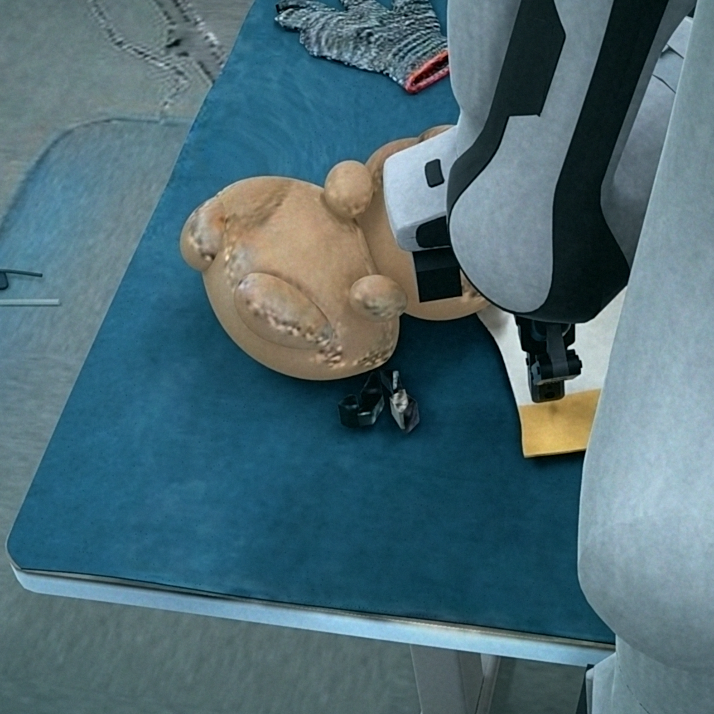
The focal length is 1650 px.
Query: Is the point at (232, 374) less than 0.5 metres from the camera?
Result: Nope.
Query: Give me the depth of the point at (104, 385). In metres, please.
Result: 1.168
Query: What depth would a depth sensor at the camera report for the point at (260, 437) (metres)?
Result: 1.117
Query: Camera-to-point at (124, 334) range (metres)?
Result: 1.201
